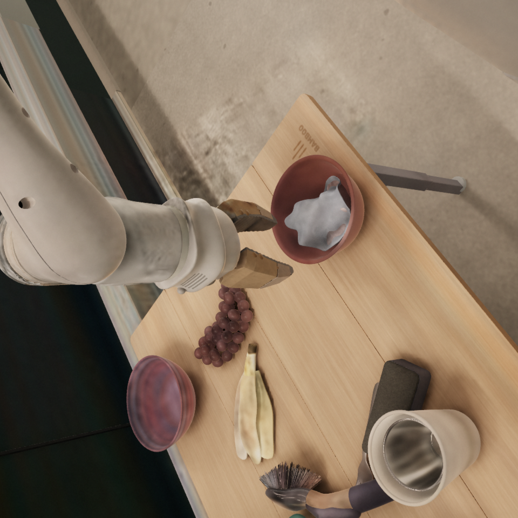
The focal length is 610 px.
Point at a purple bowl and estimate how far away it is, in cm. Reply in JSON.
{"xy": [165, 422], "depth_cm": 103.9}
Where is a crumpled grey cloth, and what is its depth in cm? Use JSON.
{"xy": [321, 229], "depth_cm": 77.2}
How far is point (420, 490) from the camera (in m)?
0.614
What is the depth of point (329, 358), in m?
0.827
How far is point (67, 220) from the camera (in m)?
0.475
